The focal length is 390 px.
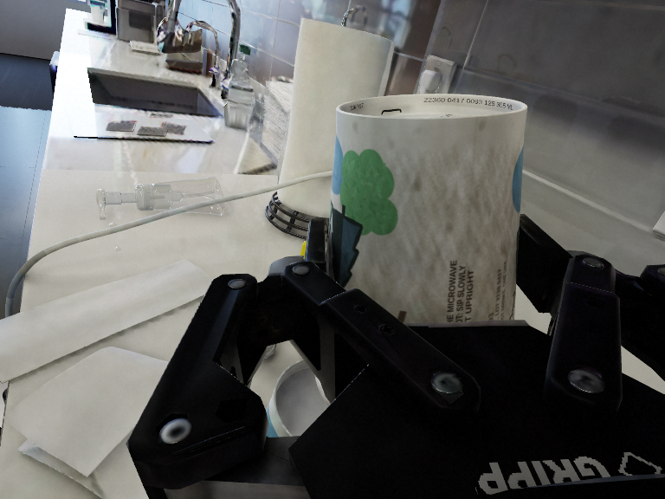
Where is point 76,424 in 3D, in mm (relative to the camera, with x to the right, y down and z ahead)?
(-196, 133, 299)

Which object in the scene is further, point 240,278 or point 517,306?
point 517,306

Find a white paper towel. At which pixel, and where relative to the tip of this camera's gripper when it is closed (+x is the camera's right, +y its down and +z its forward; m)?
(110, 307), offset (-0.280, 0.072, 0.263)

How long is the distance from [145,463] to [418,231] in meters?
0.086

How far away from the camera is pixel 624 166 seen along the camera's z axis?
0.459 m

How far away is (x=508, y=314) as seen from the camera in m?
0.138

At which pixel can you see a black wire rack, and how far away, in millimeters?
(273, 212), 694 millimeters

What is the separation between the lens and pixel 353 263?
0.430 ft

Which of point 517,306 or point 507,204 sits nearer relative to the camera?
point 507,204

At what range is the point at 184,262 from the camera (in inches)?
21.28

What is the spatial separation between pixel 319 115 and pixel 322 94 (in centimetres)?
3.0

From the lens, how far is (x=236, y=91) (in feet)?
3.738

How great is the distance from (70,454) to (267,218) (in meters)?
0.472

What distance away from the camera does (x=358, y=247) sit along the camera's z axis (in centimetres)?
12.7

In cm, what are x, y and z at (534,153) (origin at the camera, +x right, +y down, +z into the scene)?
(28.5, -13.5, 55.1)

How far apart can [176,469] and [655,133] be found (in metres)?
0.555

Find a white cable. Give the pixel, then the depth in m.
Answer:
[11,292], 0.455 m

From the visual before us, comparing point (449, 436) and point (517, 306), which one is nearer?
point (449, 436)

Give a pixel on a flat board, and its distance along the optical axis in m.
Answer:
[147, 126], 1.017 m

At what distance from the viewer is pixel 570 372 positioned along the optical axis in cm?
7.4

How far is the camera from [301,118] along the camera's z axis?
61.0 cm
